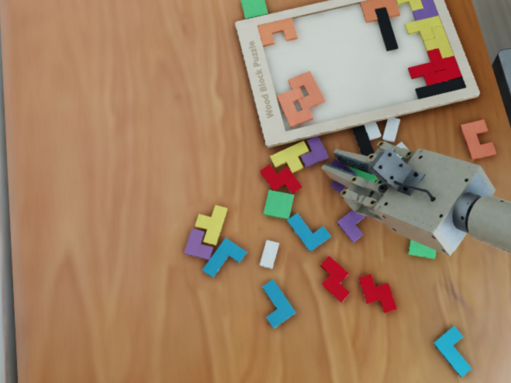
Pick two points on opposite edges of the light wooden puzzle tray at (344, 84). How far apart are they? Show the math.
Real size ≈ 26.6 cm
Edge pixels: (250, 85), (457, 35)
Apparent size = √((457 − 250)² + (85 − 35)²) = 213 px
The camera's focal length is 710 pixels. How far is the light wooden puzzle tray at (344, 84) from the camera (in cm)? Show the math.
Distance from the camera = focal length × real size / apparent size = 710 × 26.6 / 213 = 88.7 cm
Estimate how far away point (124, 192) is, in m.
0.833
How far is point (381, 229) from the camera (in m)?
0.814
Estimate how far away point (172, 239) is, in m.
0.813
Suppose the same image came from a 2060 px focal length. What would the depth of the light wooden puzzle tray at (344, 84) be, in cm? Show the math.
Distance from the camera = focal length × real size / apparent size = 2060 × 26.6 / 213 = 257.3 cm
